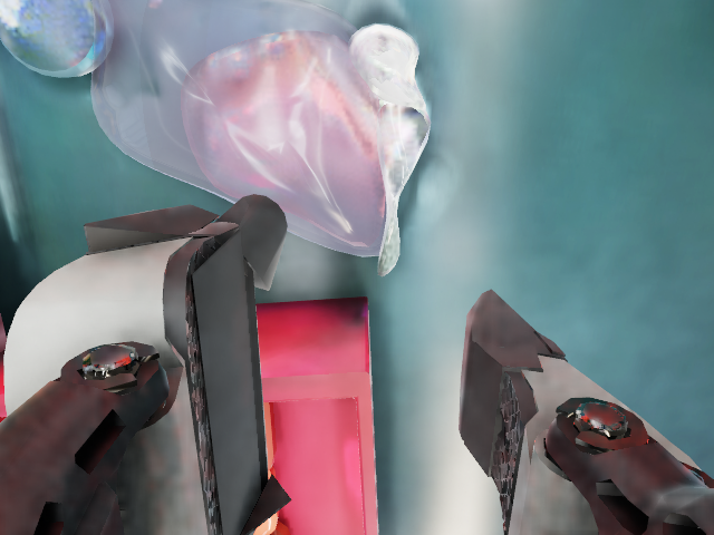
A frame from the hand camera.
how far behind point <206, 264>, depth-wise, is the twisted whitish wrapping @ <397, 144>? -> Roughly 9cm
Judging from the image, how far is point <452, 149> from the twisted whitish wrapping @ <397, 144>? -> Roughly 2cm
Depth to point <677, 376>, please. -> Roughly 19cm
Need the farther of point <126, 275> and point <563, 120> from the camera. -> Point <563, 120>
Depth ordering question: point <403, 486> in front of point <452, 149> relative to the camera? -> No
i need the depth for point <272, 221> -> Roughly 8cm
